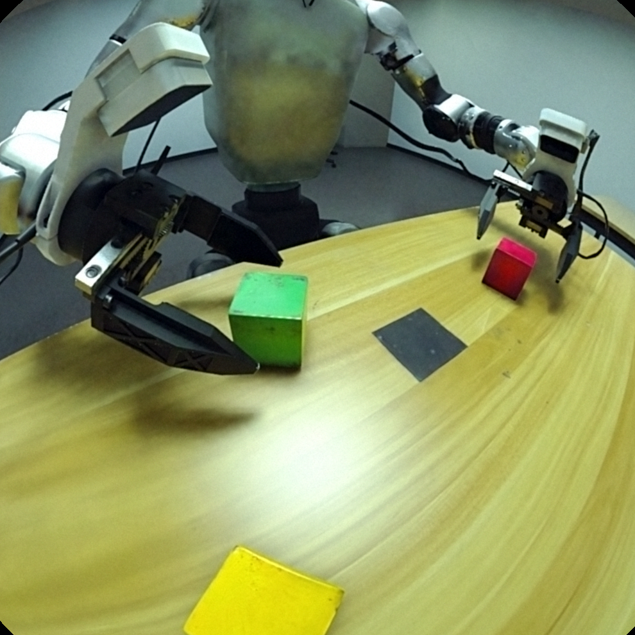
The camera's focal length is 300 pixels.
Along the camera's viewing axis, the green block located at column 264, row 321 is 15.3 centimetres out.
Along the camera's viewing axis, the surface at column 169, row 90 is 7.8 centimetres out.
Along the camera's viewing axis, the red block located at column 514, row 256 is 22.2 centimetres out.
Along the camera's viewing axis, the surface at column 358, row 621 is 7.8 centimetres out.
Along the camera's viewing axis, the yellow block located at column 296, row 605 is 6.0 centimetres out.
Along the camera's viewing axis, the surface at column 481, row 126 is 31.5 centimetres out.
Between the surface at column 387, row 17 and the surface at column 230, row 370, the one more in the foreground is the surface at column 230, row 370.
